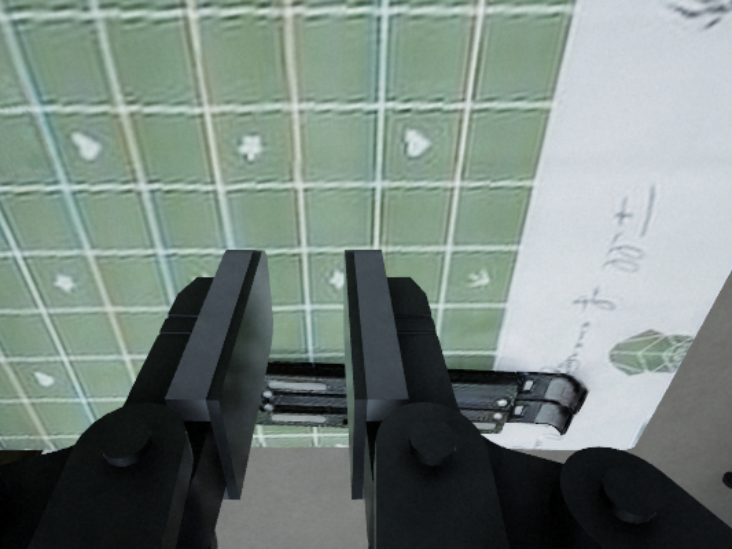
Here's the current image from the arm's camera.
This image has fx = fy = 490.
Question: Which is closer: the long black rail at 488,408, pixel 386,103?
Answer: Pixel 386,103

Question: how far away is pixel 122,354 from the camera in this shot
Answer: Around 38.1cm

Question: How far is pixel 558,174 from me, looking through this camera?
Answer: Around 31.1cm

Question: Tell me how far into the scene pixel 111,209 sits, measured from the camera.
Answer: Around 30.7cm

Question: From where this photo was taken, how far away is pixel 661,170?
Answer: Around 31.4cm

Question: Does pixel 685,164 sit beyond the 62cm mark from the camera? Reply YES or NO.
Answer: NO

